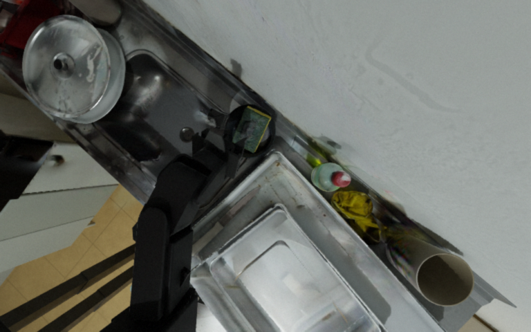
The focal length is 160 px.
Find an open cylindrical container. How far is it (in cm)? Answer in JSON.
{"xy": [451, 286], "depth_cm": 38.0}
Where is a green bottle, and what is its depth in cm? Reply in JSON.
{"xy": [317, 177], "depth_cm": 36.2}
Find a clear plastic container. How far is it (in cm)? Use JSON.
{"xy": [261, 283], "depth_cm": 45.7}
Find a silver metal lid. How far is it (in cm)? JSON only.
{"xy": [79, 49], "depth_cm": 50.0}
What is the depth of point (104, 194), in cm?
122.7
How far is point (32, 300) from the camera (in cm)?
50.0
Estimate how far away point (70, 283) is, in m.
0.585
